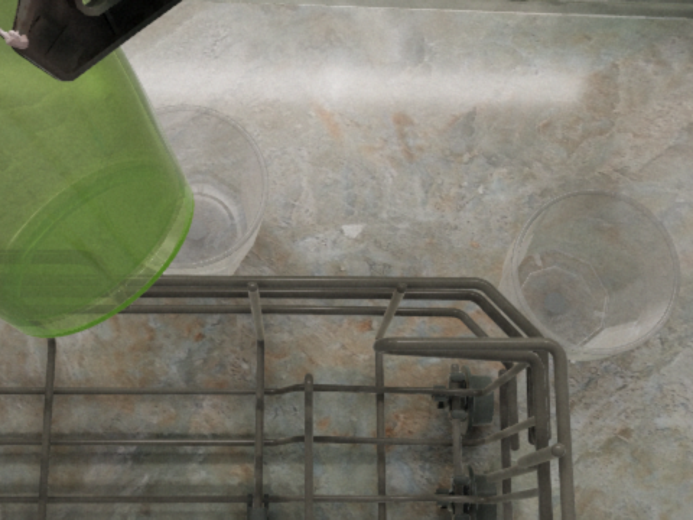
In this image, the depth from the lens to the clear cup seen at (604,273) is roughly 62.0 cm.
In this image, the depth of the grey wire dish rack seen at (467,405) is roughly 59.2 cm.
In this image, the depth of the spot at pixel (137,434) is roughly 60.1 cm.
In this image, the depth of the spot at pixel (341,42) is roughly 66.0 cm.
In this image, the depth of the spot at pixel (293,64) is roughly 65.5 cm.
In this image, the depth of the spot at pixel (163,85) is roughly 64.7 cm.
